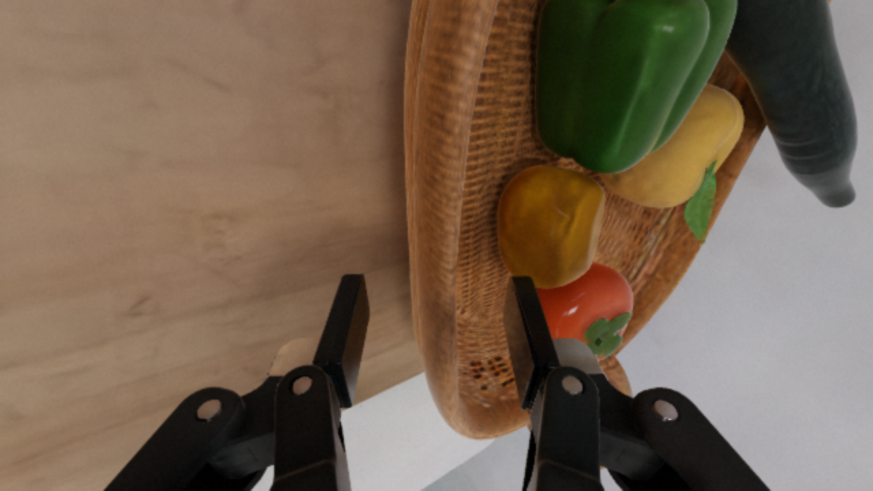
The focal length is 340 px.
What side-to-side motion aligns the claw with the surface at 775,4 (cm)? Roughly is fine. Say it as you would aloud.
right fifteen centimetres

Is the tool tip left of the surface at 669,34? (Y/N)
Y

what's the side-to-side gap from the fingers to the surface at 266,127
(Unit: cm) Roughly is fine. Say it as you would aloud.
left six centimetres

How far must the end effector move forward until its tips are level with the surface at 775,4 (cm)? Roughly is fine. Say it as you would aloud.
nine centimetres

